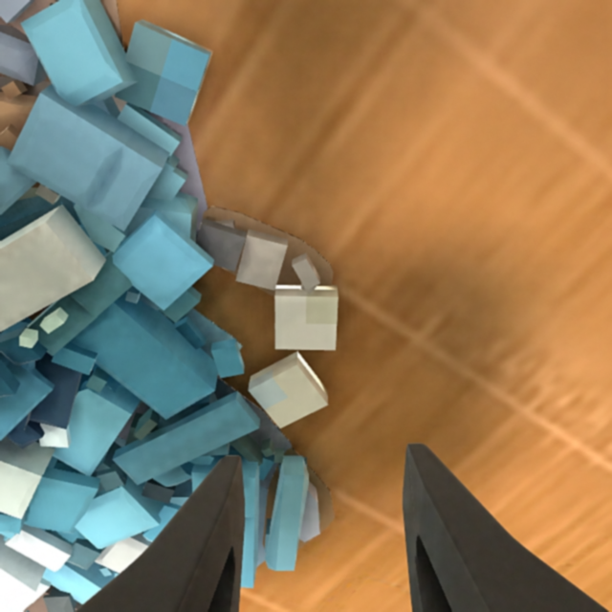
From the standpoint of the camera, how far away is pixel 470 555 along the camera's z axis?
0.07 metres

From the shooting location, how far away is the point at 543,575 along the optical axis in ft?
0.22

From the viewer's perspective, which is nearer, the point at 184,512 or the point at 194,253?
the point at 184,512

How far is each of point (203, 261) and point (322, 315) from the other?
33 millimetres

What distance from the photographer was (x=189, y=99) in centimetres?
13.0

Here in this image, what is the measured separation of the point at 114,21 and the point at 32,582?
0.507ft

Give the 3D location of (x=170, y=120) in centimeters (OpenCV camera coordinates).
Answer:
(-2.8, -3.8, 13.2)

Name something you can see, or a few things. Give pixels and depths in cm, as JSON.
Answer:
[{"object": "white block", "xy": [295, 331], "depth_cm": 15.8}, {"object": "white brick", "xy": [61, 269], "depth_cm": 12.9}, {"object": "blue block", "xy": [167, 66], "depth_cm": 12.7}]

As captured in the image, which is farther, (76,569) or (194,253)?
(76,569)

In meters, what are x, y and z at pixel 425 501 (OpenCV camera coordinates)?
(0.017, 0.027, 0.090)

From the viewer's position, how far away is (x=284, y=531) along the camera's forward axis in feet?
0.61

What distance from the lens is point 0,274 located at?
13.0cm

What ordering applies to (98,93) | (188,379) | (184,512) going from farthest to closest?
(188,379) → (98,93) → (184,512)

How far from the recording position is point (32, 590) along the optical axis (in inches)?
7.29

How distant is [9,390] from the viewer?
0.465ft

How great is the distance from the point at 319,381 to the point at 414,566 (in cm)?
7.7

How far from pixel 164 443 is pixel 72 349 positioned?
0.04 meters

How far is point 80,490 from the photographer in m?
0.17
